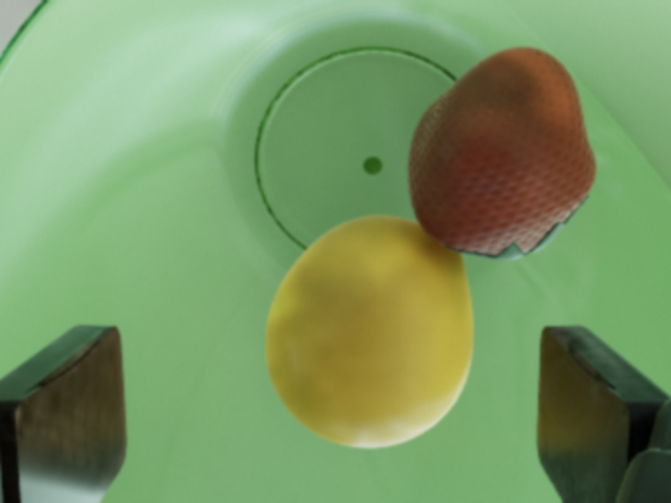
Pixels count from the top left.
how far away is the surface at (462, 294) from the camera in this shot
Its depth is about 0.185m.
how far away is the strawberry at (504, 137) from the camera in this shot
Its depth is about 0.162m.
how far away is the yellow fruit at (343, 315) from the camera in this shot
Its depth is about 0.177m.
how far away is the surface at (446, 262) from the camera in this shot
Its depth is about 0.184m.
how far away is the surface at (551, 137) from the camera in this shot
Its depth is about 0.163m.
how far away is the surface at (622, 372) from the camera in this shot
Its depth is about 0.090m.
